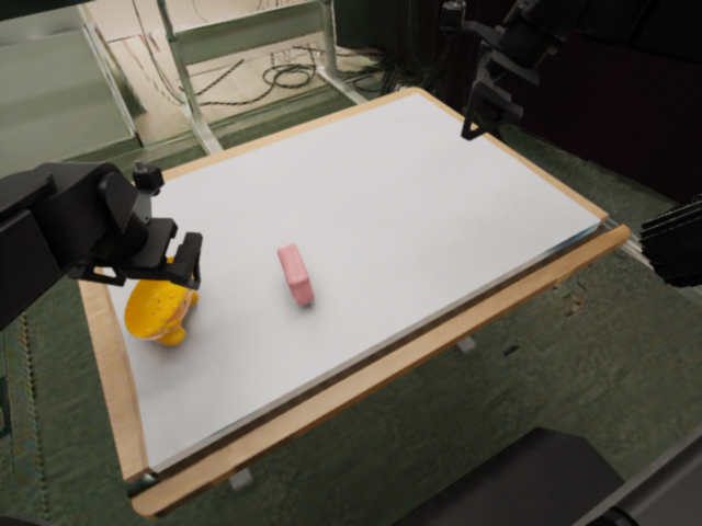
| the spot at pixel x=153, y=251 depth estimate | 0.487 m |
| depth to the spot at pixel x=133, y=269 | 0.484 m |
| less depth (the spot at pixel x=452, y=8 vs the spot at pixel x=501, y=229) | the spot at pixel x=452, y=8 |
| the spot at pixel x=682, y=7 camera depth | 0.450 m |
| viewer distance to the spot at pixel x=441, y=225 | 0.723 m |
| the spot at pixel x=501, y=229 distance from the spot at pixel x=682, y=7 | 0.345 m |
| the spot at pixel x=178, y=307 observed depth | 0.562 m |
